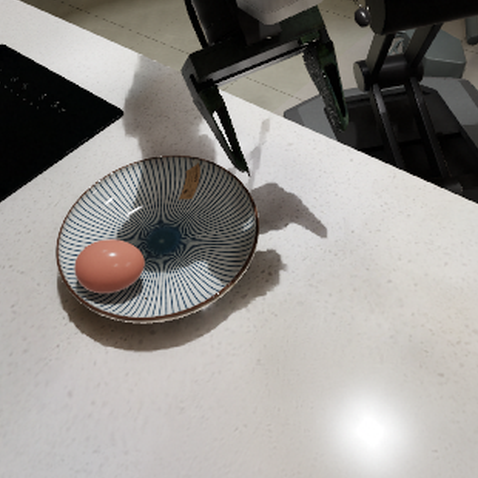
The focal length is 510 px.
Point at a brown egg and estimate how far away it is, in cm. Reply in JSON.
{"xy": [104, 275], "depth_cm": 40.0}
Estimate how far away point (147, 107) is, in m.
0.630
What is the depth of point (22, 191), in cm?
55.7
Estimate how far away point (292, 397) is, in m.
0.362
